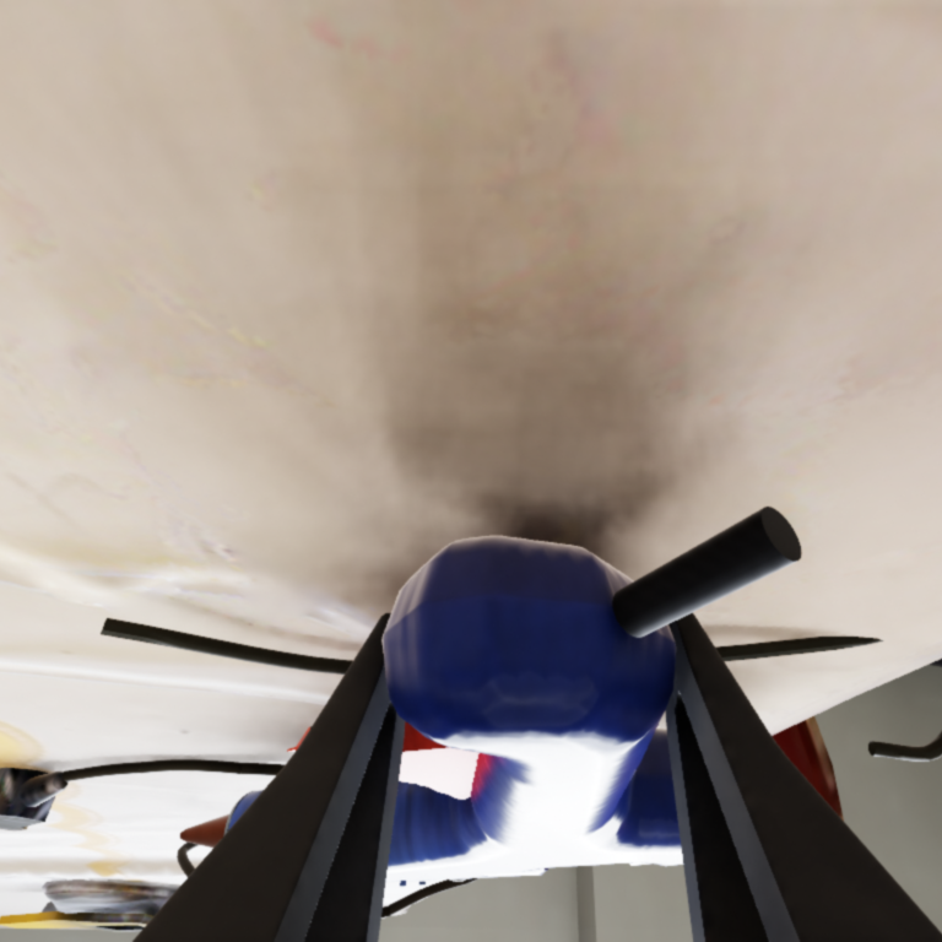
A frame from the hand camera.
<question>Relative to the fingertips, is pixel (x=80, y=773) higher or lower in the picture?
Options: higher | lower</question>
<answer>lower</answer>
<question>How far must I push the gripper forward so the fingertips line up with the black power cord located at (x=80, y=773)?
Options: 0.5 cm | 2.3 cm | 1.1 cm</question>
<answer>2.3 cm</answer>
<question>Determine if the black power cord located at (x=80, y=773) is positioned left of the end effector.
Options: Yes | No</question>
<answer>Yes</answer>
